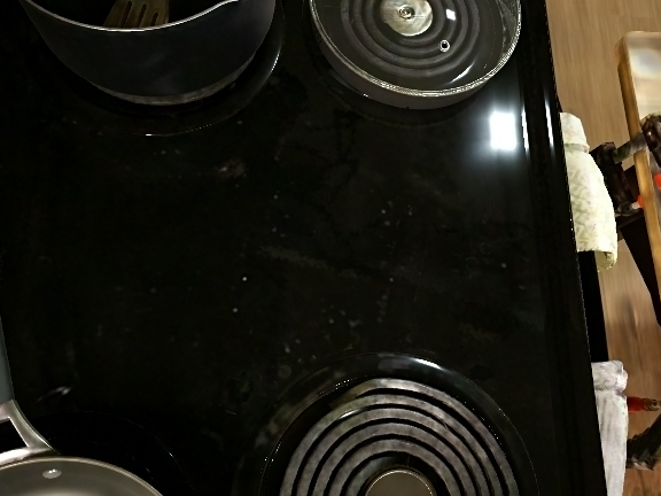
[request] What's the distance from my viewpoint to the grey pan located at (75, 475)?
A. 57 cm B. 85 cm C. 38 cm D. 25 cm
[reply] C
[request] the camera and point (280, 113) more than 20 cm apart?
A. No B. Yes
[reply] B
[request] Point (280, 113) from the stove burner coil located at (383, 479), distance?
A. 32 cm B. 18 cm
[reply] A
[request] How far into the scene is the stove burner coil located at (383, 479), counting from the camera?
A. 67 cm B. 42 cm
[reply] B
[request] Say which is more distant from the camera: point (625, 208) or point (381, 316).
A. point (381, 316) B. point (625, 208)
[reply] B
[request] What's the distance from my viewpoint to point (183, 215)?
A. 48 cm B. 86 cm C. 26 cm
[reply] A
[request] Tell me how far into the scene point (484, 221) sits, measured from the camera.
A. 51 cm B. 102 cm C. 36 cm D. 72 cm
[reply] A
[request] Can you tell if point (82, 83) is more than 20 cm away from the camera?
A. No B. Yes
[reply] B
